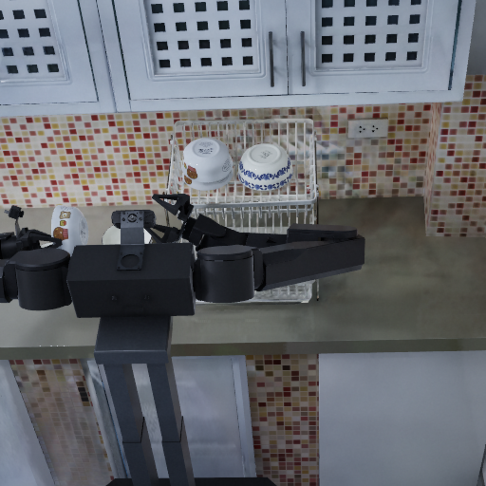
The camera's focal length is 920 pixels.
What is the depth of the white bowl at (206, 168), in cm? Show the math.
Actual size ~ 13.7 cm
Opposite edges: (182, 159), (232, 159)
Apparent size = 232 - 182 = 50 px
Distance = focal length * actual size / apparent size = 920 * 13.7 / 50 = 252.1 cm
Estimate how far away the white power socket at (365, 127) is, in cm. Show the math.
Actual size ~ 11.8 cm
Opposite edges: (348, 128), (388, 126)
Apparent size = sqrt((388 - 348)**2 + (128 - 126)**2) = 40 px
Distance = focal length * actual size / apparent size = 920 * 11.8 / 40 = 271.4 cm
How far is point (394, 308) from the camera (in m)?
2.61
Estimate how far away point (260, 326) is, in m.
2.60
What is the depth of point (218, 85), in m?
2.29
